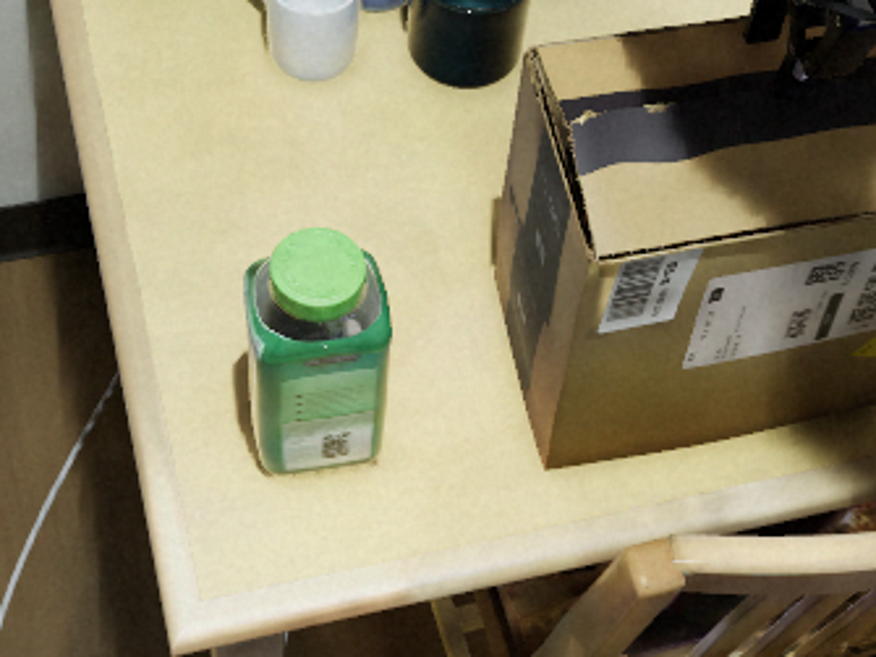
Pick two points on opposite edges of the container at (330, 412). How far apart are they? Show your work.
True span ≈ 8.9 cm
Opposite edges: (248, 368), (389, 357)
Apparent span = √((389 - 248)² + (368 - 357)²) = 141 px
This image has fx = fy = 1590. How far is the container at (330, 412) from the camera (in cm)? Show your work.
Distance = focal length × true span / apparent span = 1590 × 8.9 / 141 = 100.4 cm
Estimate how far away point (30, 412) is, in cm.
199.1
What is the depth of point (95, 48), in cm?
130.3
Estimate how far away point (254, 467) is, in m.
1.09
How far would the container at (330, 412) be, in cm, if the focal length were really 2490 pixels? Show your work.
Distance = focal length × true span / apparent span = 2490 × 8.9 / 141 = 157.2 cm
